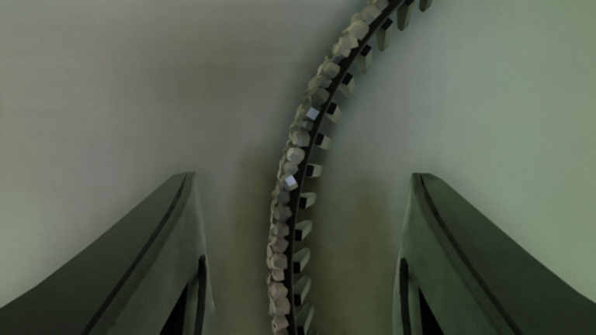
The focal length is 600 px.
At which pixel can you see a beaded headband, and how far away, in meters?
[323,79], 0.094 meters

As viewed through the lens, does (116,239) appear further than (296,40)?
No

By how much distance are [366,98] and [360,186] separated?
0.054ft

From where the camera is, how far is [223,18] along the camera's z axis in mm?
110

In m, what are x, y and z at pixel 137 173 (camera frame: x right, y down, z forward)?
(-0.030, 0.001, 0.112)

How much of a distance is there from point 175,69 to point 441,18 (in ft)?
0.16

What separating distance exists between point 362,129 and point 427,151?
1.3 cm

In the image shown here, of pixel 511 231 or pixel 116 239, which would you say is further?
pixel 511 231

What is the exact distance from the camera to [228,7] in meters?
0.11

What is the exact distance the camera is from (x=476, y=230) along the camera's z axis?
6.6 cm

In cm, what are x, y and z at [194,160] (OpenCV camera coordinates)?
(-1.9, -0.1, 11.2)

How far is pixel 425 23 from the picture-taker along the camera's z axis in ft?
0.36

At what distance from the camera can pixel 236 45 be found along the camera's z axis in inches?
4.36

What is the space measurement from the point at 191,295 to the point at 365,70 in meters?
0.05

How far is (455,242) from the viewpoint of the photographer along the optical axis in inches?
2.50

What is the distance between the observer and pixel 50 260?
0.11 meters

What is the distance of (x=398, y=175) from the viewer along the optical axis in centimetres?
11.3

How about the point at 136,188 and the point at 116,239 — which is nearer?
the point at 116,239
